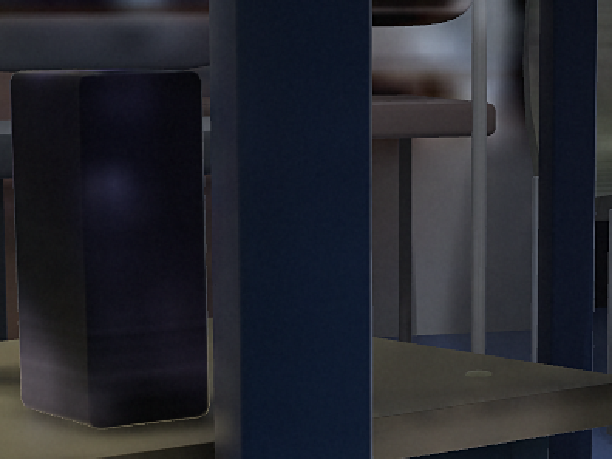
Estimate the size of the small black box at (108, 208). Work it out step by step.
Real size ≈ 13.5 cm
Endpoints: (105, 68), (115, 427)
Size in pixels = √((115 - 105)² + (427 - 68)²) = 359 px
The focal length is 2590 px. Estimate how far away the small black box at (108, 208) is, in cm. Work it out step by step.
Distance from the camera = focal length · real size / size in pixels = 2590 · 13.5 / 359 = 97.4 cm
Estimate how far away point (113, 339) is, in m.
0.979
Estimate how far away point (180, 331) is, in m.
0.994
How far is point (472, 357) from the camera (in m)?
1.159
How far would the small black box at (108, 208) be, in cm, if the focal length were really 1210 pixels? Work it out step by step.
Distance from the camera = focal length · real size / size in pixels = 1210 · 13.5 / 359 = 45.5 cm
